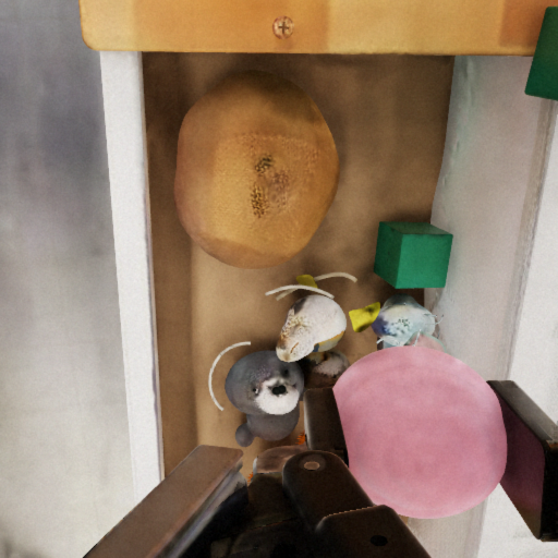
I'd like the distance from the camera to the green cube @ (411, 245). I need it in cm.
32
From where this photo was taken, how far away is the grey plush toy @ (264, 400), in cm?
31
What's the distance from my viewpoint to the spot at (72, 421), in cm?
88
